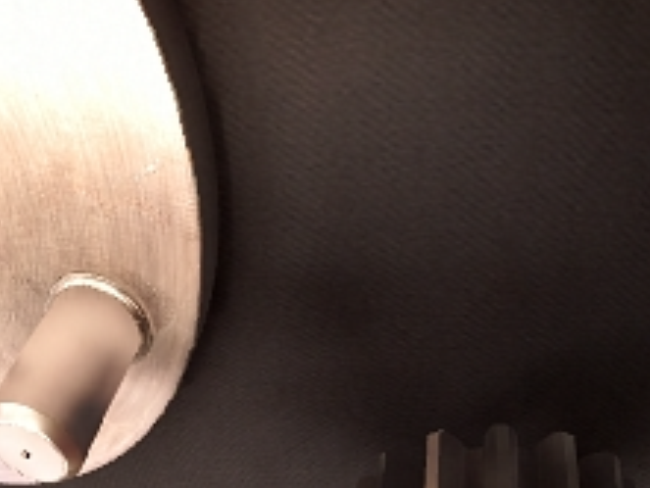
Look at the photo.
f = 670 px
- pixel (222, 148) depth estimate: 8.8 cm
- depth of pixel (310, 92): 8.2 cm
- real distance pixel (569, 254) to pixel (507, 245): 0.9 cm
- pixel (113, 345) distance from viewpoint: 8.7 cm
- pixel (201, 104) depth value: 8.3 cm
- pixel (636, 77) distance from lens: 7.3 cm
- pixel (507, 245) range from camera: 8.9 cm
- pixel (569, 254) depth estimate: 8.7 cm
